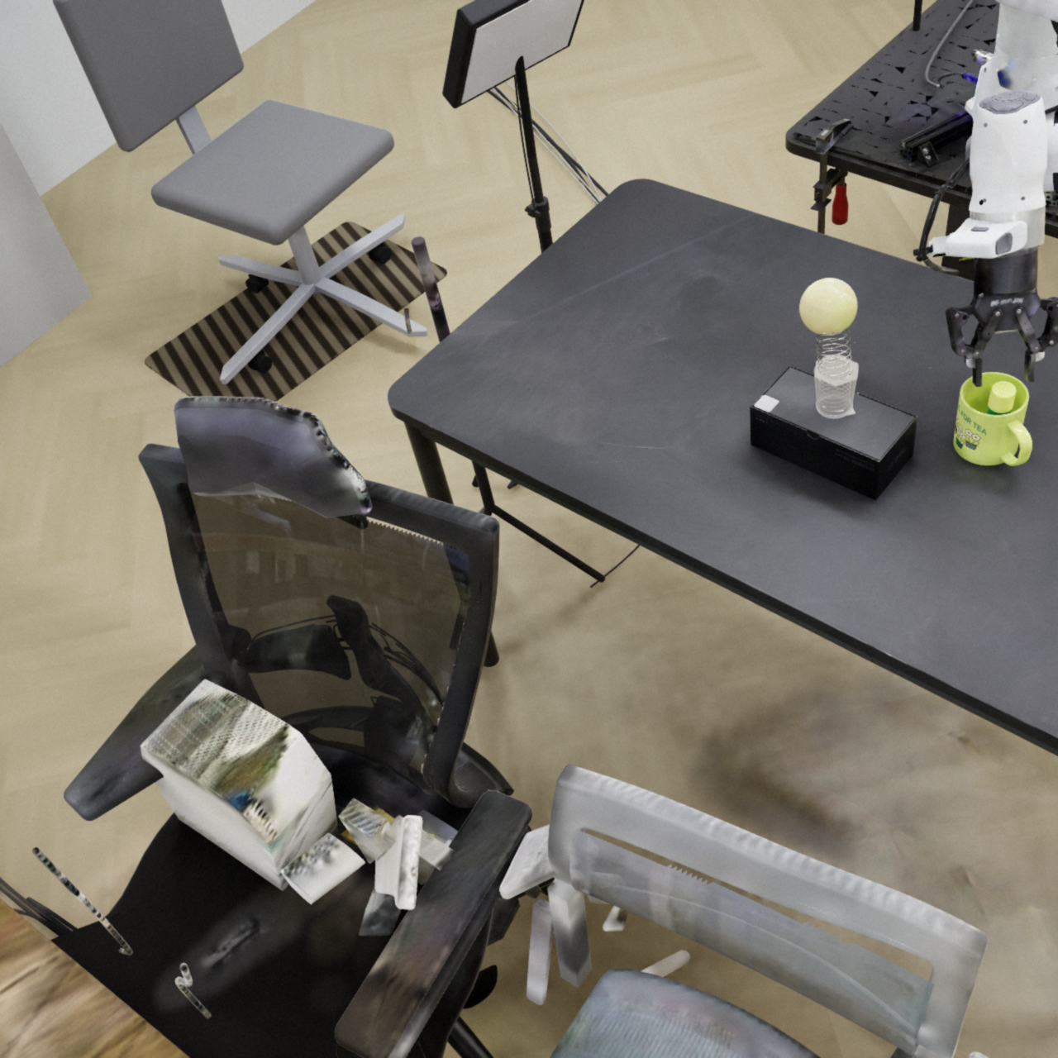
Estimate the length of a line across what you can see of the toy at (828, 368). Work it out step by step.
Real span ≈ 19.4 cm
Edge pixels: (827, 277), (829, 418)
Span in the image = √((829 − 827)² + (418 − 277)²) = 141 px
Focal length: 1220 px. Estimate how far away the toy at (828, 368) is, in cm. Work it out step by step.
Depth = focal length × real span / span in the image = 1220 × 19.4 / 141 = 167.9 cm
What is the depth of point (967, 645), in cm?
147.4
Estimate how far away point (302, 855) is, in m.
1.546
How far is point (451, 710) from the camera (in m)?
1.577
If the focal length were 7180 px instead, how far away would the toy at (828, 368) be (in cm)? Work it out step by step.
Depth = focal length × real span / span in the image = 7180 × 19.4 / 141 = 987.9 cm
